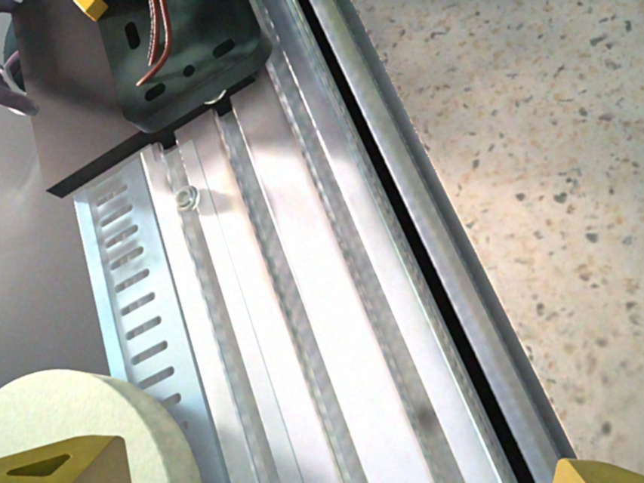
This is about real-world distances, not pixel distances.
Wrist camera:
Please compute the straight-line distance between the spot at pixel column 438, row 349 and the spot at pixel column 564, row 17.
126 millimeters
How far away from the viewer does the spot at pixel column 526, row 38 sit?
244 millimeters
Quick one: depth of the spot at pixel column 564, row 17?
240 millimeters
